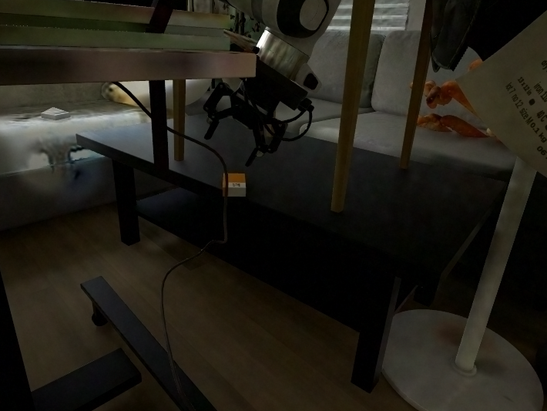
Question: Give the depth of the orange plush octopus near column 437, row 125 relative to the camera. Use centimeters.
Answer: About 149.3 centimeters from the camera.

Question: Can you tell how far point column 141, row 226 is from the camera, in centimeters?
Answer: The camera is 157.4 centimeters from point column 141, row 226.

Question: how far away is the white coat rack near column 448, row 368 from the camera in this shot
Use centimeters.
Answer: Somewhere near 95.2 centimeters.

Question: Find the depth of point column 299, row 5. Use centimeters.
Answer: I'd say 50.7 centimeters.

